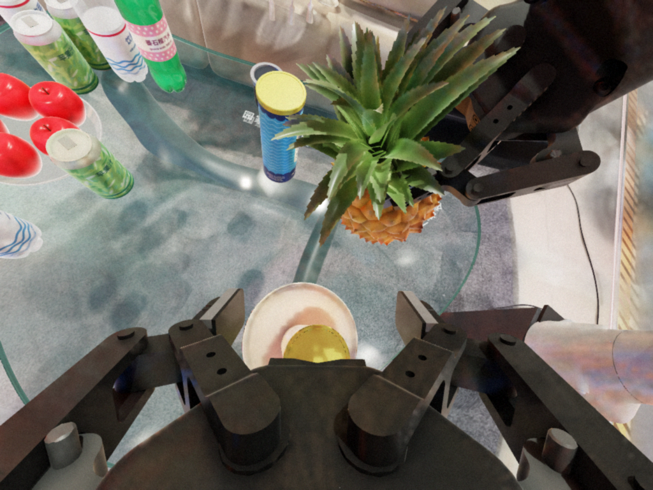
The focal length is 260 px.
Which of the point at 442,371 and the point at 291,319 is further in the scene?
the point at 291,319

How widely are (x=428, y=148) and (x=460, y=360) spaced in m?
0.099

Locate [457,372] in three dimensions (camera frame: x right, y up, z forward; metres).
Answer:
(0.049, -0.047, 0.096)

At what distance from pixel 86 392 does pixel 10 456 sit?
0.016 m

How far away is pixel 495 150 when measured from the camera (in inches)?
42.53

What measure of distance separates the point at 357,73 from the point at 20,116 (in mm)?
668

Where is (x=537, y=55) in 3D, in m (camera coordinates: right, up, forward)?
(0.113, 0.101, 0.138)

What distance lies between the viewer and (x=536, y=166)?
13.5 centimetres

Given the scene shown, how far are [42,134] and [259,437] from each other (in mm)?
611

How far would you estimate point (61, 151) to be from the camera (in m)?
0.372

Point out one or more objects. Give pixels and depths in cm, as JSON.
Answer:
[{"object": "green soda bottle", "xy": [168, 71], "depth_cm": 50.3}, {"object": "red apple", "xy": [61, 106], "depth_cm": 44.1}, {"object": "green can", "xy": [99, 175], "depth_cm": 40.6}, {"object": "pineapple", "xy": [365, 97], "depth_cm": 11.7}]

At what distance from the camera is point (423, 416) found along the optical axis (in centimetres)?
6.3

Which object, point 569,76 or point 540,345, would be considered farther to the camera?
point 540,345

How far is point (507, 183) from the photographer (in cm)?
13.9

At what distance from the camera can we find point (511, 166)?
115.1cm

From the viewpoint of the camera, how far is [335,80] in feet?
0.355

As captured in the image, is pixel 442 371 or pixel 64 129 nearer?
pixel 442 371

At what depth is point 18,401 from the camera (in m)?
0.662
